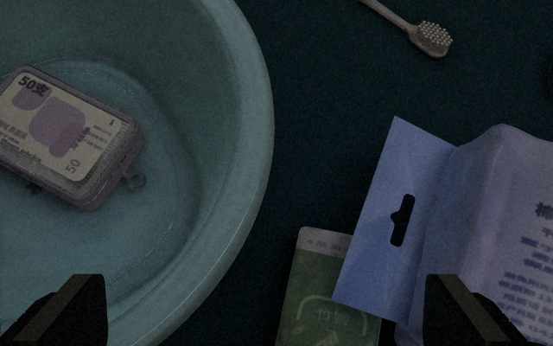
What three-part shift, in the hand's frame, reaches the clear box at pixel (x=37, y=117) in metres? Left by 0.134 meters, then up by 0.031 meters, then forward by 0.170 meters
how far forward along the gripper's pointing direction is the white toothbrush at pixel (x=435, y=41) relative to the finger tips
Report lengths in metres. 0.231 meters
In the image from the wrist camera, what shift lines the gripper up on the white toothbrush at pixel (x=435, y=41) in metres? Right by 0.109 meters, then up by 0.074 meters
